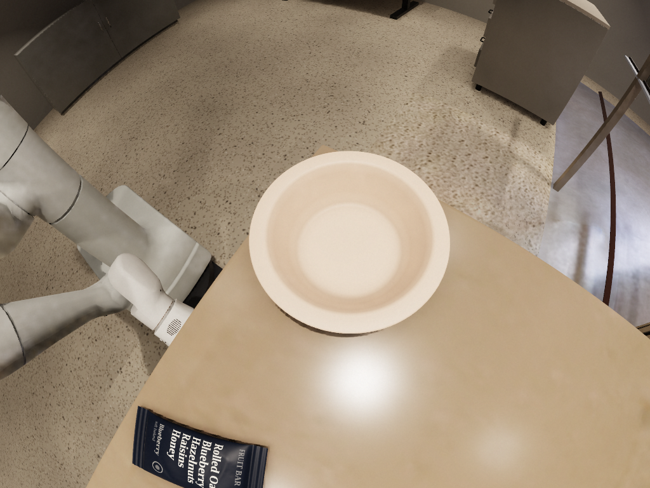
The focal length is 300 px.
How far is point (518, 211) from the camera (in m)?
1.26
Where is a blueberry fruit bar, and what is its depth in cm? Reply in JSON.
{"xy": [188, 460], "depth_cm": 17.5}
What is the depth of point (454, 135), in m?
1.48
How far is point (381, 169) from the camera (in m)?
0.25
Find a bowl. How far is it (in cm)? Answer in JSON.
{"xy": [318, 253], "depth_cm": 25.8}
